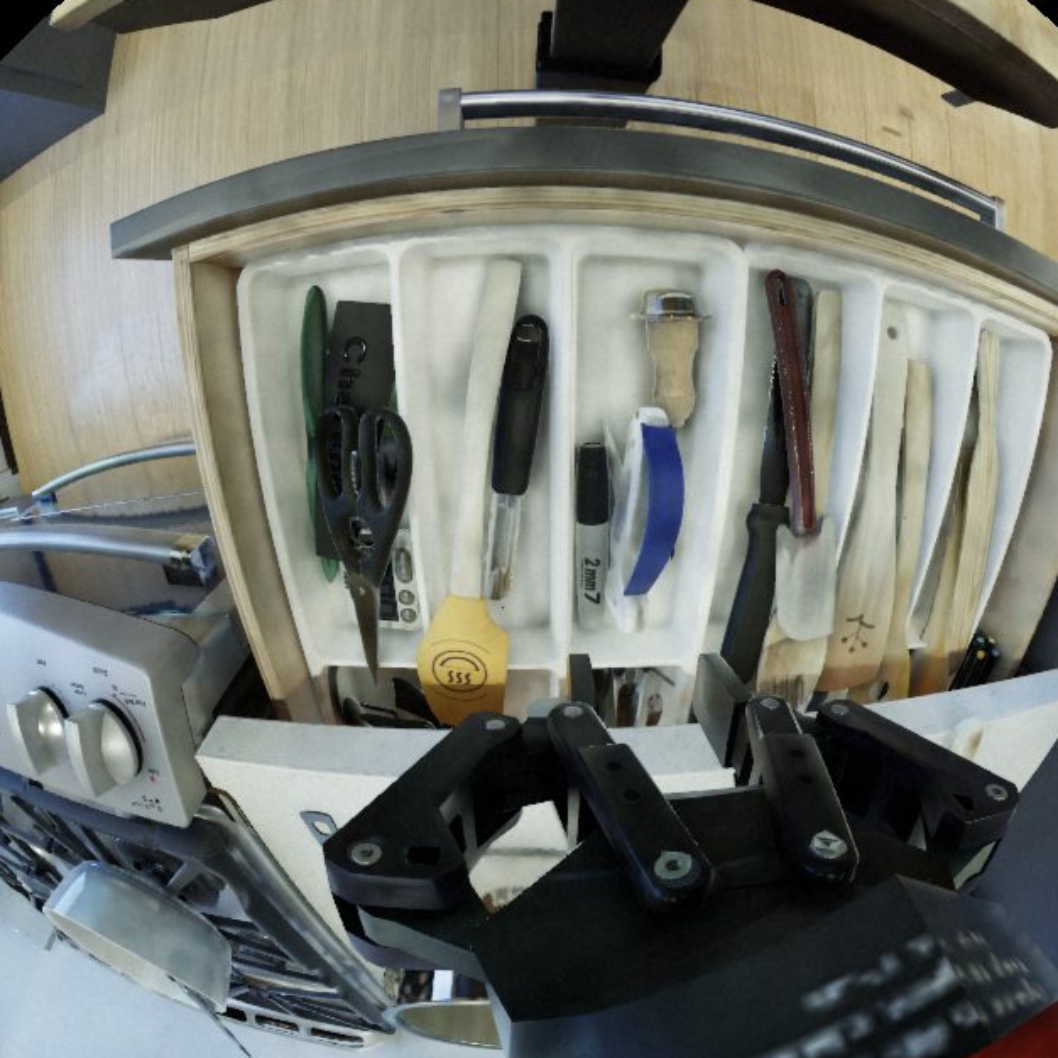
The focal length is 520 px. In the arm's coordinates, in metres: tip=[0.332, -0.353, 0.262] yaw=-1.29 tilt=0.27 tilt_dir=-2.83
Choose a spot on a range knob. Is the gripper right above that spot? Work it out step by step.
Range knob: at (41, 737)
Where the gripper would land: (591, 494)
Gap right in the image ≈ -0.359 m
Gap up in the image ≈ -0.082 m
Image right, in the arm's axes = (cos(yaw), sin(yaw)) = (cos(-1.29), sin(-1.29)) = (0.277, -0.961)
Image up, in the arm's axes = (-sin(yaw), cos(yaw)) = (0.961, 0.277)
Move = gap right · image right + gap up · image up = -0.359 · (0.277, -0.961) + (-0.082) · (0.961, 0.277) = (-0.178, 0.322) m
Goal = tip + move = (0.332, -0.353) + (-0.178, 0.322) = (0.154, -0.031) m
Length of the move = √((-0.178)² + 0.322²) = 0.368 m
Lined up (within 0.02 m)? 0.368 ≥ 0.02, so no
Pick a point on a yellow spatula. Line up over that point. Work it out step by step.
Yellow spatula: at (470, 680)
Where the gripper would land: (591, 494)
Gap right in the image ≈ -0.081 m
Gap up in the image ≈ -0.121 m
Image right, in the arm's axes = (cos(yaw), sin(yaw)) = (cos(-1.29), sin(-1.29)) = (0.277, -0.961)
Image up, in the arm's axes = (-sin(yaw), cos(yaw)) = (0.961, 0.277)
Move = gap right · image right + gap up · image up = -0.081 · (0.277, -0.961) + (-0.121) · (0.961, 0.277) = (-0.139, 0.044) m
Goal = tip + move = (0.332, -0.353) + (-0.139, 0.044) = (0.193, -0.309) m
Length of the move = √((-0.139)² + 0.044²) = 0.146 m
Lined up to begin with (within 0.02 m)? 0.146 ≥ 0.02, so no
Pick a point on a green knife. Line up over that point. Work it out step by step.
Green knife: at (310, 340)
Where the gripper would land: (591, 494)
Gap right in the image ≈ -0.175 m
Gap up in the image ≈ 0.106 m
Image right, in the arm's axes = (cos(yaw), sin(yaw)) = (cos(-1.29), sin(-1.29)) = (0.277, -0.961)
Image up, in the arm's axes = (-sin(yaw), cos(yaw)) = (0.961, 0.277)
Move = gap right · image right + gap up · image up = -0.175 · (0.277, -0.961) + 0.106 · (0.961, 0.277) = (0.053, 0.198) m
Goal = tip + move = (0.332, -0.353) + (0.053, 0.198) = (0.385, -0.155) m
Length of the move = √(0.053² + 0.198²) = 0.205 m
Lined up to begin with (within 0.02 m)? 0.205 ≥ 0.02, so no
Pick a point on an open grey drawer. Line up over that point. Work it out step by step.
Open grey drawer: at (325, 181)
Where the gripper would land: (591, 494)
Gap right in the image ≈ -0.120 m
Gap up in the image ≈ 0.177 m
Image right, in the arm's axes = (cos(yaw), sin(yaw)) = (cos(-1.29), sin(-1.29)) = (0.277, -0.961)
Image up, in the arm's axes = (-sin(yaw), cos(yaw)) = (0.961, 0.277)
Move = gap right · image right + gap up · image up = -0.120 · (0.277, -0.961) + 0.177 · (0.961, 0.277) = (0.137, 0.164) m
Goal = tip + move = (0.332, -0.353) + (0.137, 0.164) = (0.469, -0.189) m
Length of the move = √(0.137² + 0.164²) = 0.214 m
Lined up to begin with (within 0.02 m)? 0.214 ≥ 0.02, so no
